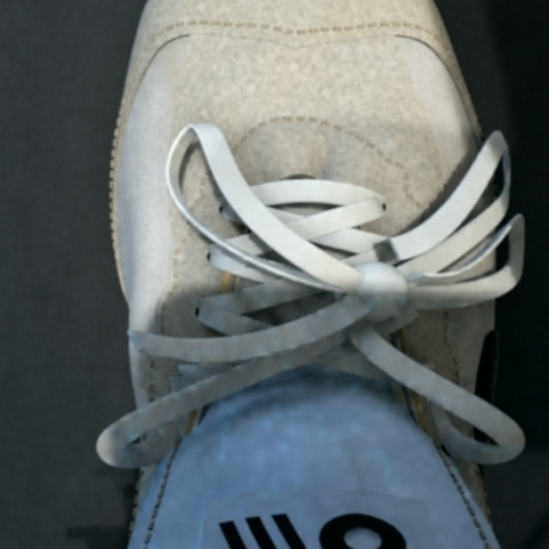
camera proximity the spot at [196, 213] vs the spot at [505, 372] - The spot at [196, 213].
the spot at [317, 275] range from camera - 5.1 inches.
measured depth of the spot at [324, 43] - 6.5 inches.
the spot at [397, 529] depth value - 3.9 inches.
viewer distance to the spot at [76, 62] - 8.7 inches.
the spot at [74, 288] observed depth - 9.0 inches.
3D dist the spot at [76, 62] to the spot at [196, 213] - 3.8 inches.
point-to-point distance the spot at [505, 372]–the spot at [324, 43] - 5.5 inches.
